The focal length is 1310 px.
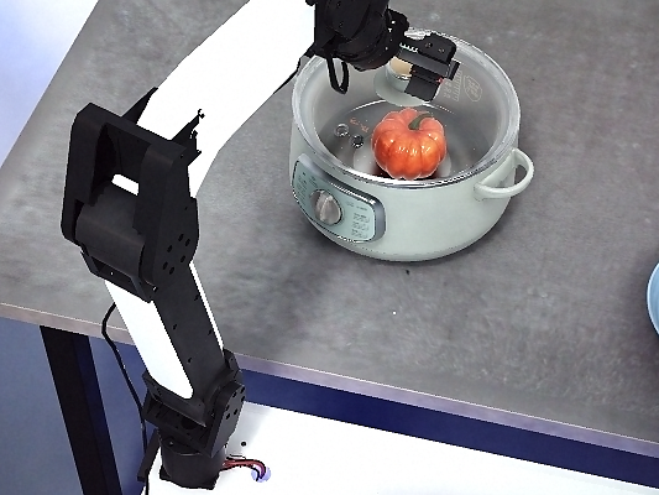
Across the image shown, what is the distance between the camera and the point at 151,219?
35.76 inches

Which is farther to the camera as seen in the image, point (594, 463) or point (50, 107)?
point (594, 463)

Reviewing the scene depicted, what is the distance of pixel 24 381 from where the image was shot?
2.216m

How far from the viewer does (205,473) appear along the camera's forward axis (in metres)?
1.218

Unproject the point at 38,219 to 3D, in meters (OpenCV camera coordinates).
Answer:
(-0.323, -0.031, 1.452)

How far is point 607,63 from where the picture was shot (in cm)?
162.9

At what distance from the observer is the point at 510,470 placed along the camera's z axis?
1253mm

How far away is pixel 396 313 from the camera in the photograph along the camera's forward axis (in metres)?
1.375

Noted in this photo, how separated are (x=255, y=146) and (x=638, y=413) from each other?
53.5 cm

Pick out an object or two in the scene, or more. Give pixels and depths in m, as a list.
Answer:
- steamer (365, 232): 1.350 m

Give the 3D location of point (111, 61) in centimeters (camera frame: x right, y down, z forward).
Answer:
(-27.0, -23.1, 162.1)

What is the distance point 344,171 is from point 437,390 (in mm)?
238

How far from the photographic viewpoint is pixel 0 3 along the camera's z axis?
213.9cm

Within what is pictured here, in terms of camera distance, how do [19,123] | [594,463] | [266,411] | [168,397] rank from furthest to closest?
[19,123] > [594,463] > [266,411] > [168,397]

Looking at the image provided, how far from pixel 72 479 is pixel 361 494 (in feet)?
3.218

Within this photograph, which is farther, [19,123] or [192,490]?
[19,123]

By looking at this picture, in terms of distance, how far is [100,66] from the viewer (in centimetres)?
161.5

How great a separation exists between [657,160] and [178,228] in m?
0.770
